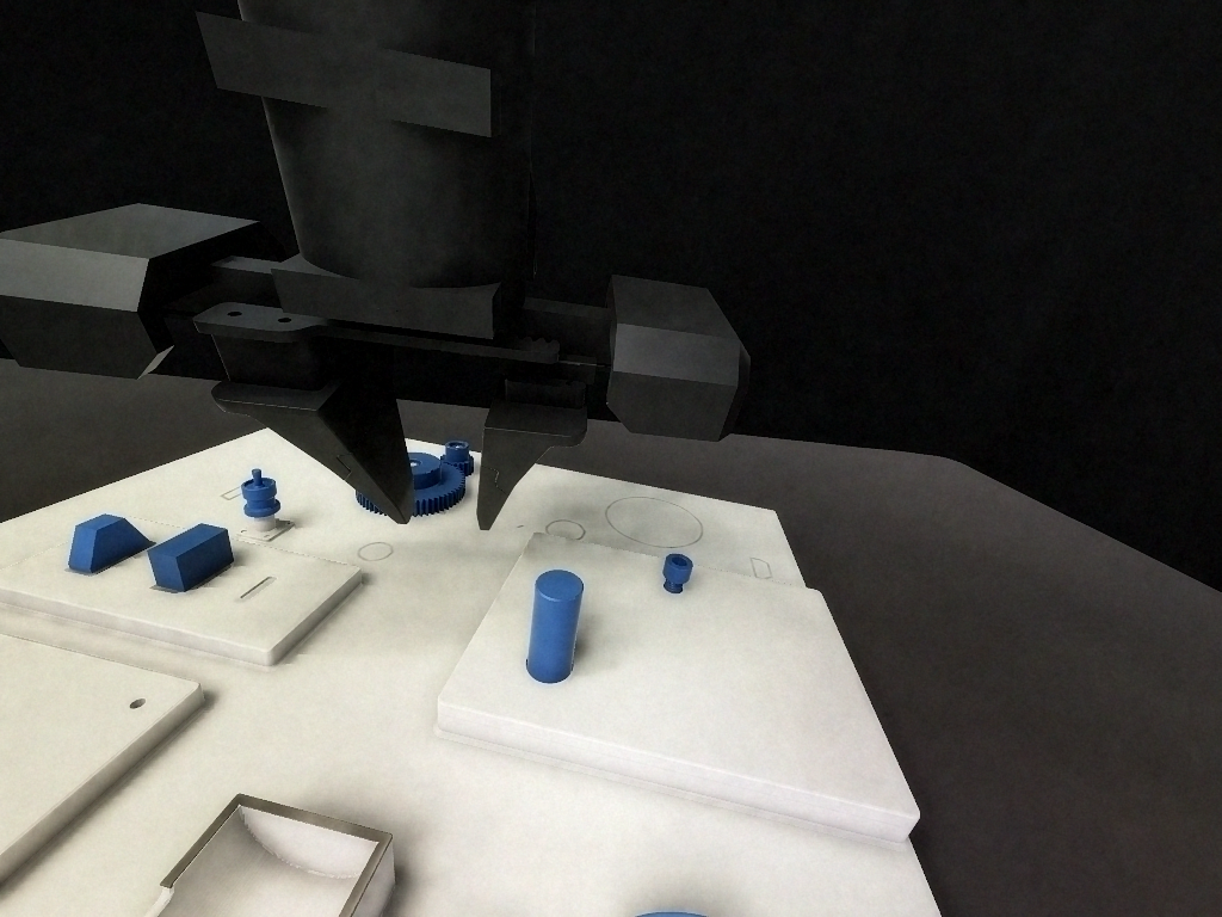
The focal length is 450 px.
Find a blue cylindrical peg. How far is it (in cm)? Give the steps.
Pixel: (559, 623)
Edge pixels: (548, 683), (561, 569)
Size in pixels = √((561 − 548)² + (683 − 569)²) = 115 px
Physical size ≈ 3.9 cm
Depth = focal length × physical size / size in pixels = 450 × 3.9 / 115 = 15.3 cm
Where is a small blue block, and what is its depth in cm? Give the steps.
Pixel: (90, 542)
Edge pixels: (91, 519), (113, 562)
Size in pixels = √((113 − 91)² + (562 − 519)²) = 48 px
Physical size ≈ 1.9 cm
Depth = focal length × physical size / size in pixels = 450 × 1.9 / 48 = 17.8 cm
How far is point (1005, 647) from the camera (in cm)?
23.9
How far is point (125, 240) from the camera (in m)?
0.110
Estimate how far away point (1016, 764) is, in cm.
17.5
